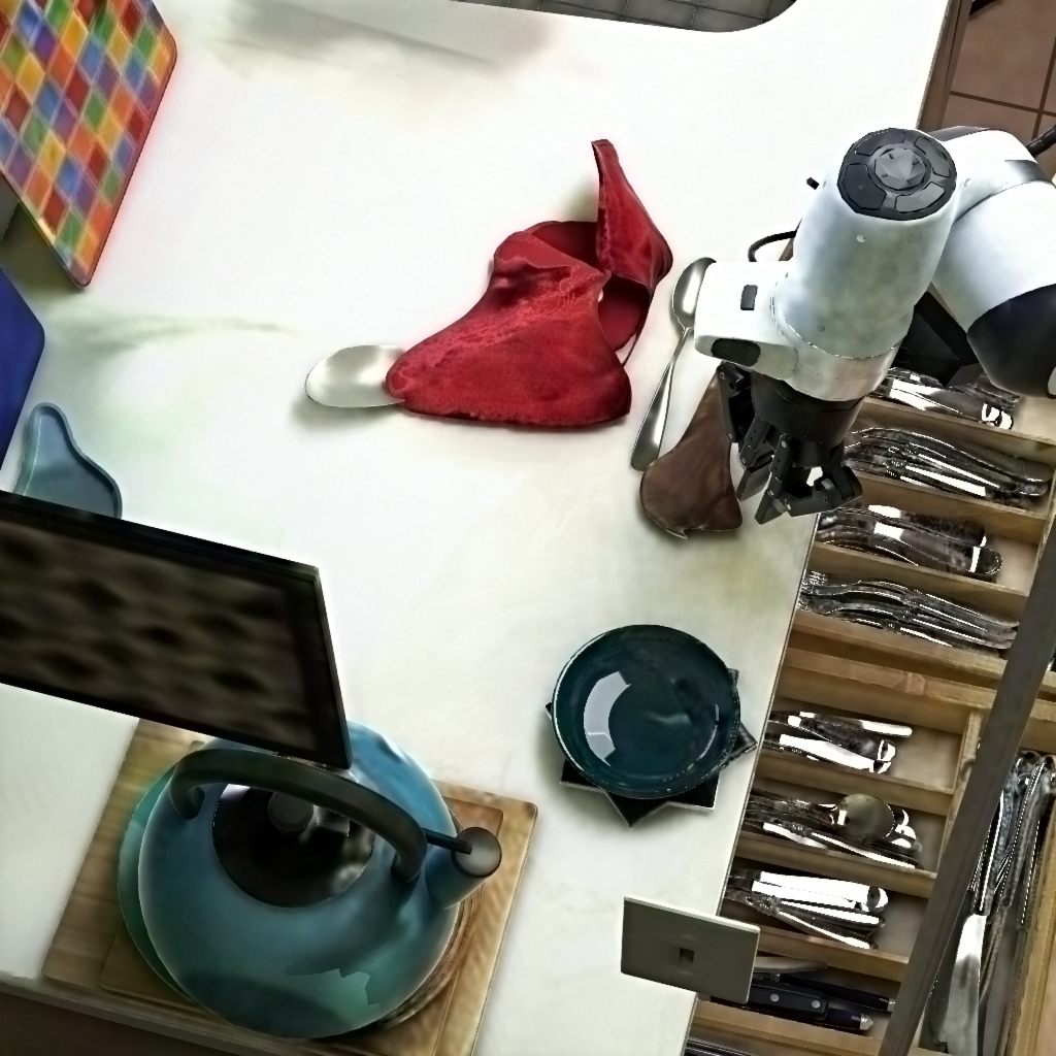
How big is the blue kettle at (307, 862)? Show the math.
Real size ≈ 20.5 cm
Edges: (212, 1013), (387, 737)
Size in the image = √((387 - 212)² + (1013 - 737)²) = 327 px
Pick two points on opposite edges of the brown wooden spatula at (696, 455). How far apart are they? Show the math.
Real size ≈ 5.8 cm
Edges: (651, 462), (731, 451)
Size in the image = √((731 - 651)² + (462 - 451)²) = 81 px
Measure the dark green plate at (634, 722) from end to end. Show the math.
Real size ≈ 12.9 cm
Edges: (550, 711), (740, 711)
Size in the image = 740 - 550 = 190 px
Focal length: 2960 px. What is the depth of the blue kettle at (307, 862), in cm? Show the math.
Distance from the camera = focal length × real size / size in the image = 2960 × 20.5 / 327 = 185.6 cm
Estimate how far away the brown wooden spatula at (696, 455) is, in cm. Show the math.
Distance from the camera = focal length × real size / size in the image = 2960 × 5.8 / 81 = 212.0 cm
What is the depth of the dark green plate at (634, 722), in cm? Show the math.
Distance from the camera = focal length × real size / size in the image = 2960 × 12.9 / 190 = 201.0 cm
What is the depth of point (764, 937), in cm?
213.9
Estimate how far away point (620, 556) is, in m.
2.097
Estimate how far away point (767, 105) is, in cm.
226.7
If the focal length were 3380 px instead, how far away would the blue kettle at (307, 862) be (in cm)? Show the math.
Distance from the camera = focal length × real size / size in the image = 3380 × 20.5 / 327 = 211.9 cm
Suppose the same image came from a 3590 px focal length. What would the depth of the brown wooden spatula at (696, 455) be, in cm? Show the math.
Distance from the camera = focal length × real size / size in the image = 3590 × 5.8 / 81 = 257.1 cm
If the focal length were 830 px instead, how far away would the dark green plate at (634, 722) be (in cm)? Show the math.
Distance from the camera = focal length × real size / size in the image = 830 × 12.9 / 190 = 56.4 cm
